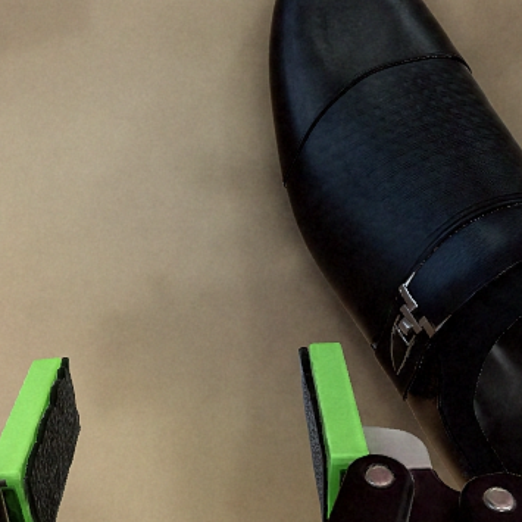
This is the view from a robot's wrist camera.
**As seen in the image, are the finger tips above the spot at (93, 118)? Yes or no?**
No.

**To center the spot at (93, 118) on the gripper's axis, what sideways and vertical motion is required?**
To center the spot at (93, 118) on the tool axis, the gripper moves 5.2 cm to the left and 1.8 cm up.

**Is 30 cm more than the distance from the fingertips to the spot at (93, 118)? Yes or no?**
yes

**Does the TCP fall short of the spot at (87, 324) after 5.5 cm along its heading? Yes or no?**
yes

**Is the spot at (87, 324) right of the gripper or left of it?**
Left for the spot at (87, 324).

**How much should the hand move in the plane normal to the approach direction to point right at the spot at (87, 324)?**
Move 5.6 cm to the left and 6.9 cm down.

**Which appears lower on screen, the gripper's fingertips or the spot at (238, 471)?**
In the picture, the spot at (238, 471) appears lower than the gripper's fingertips.

